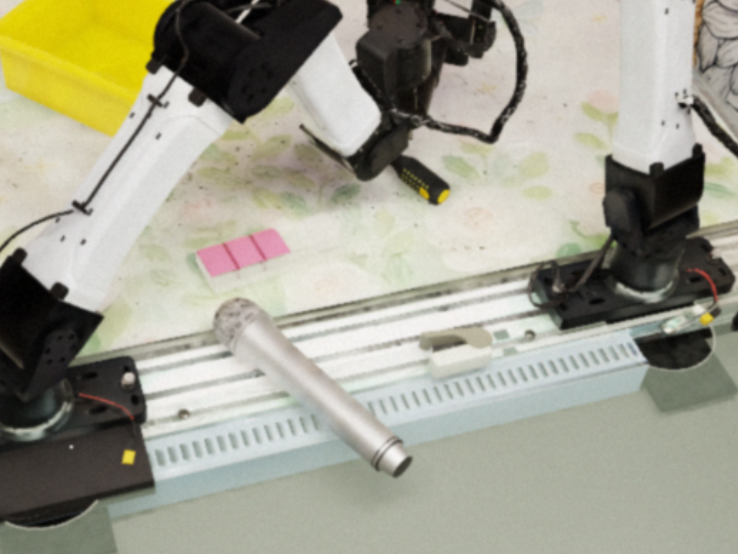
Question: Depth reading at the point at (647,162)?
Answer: About 103.4 centimeters

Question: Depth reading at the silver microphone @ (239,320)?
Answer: About 103.2 centimeters

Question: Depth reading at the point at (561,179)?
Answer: About 127.7 centimeters

